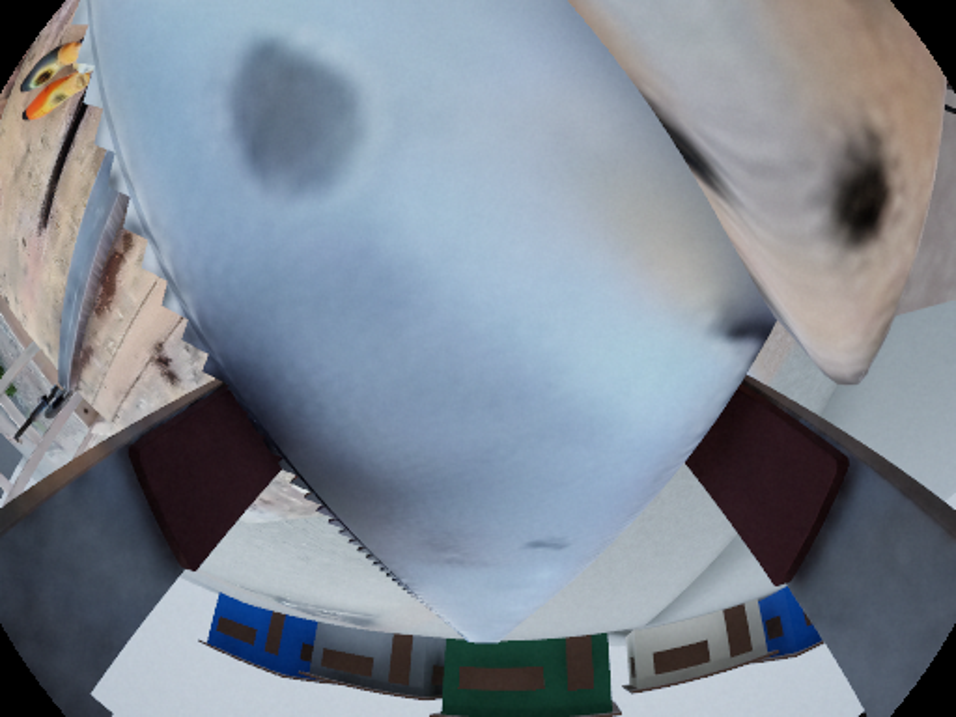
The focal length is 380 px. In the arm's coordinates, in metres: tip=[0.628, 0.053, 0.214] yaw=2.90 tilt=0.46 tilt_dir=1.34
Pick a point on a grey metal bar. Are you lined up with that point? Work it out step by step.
Grey metal bar: at (92, 254)
Spot straight below the gripper: (491, 173)
Gap right in the image ≈ -0.378 m
Gap up in the image ≈ 0.000 m
Image right, in the arm's axes = (cos(yaw), sin(yaw)) = (cos(2.90), sin(2.90)) = (-0.971, 0.239)
Image up, in the arm's axes = (-sin(yaw), cos(yaw)) = (-0.239, -0.971)
Move = gap right * image right + gap up * image up = -0.378 * (-0.971, 0.239) + 0.000 * (-0.239, -0.971) = (0.367, -0.090) m
Target = tip + move = (0.628, 0.053) + (0.367, -0.090) = (0.995, -0.037) m
Length of the move = sqrt(0.367^2 + (-0.090)^2) = 0.378 m
Lined up (within 0.02 m)? 0.378 >= 0.02, so no
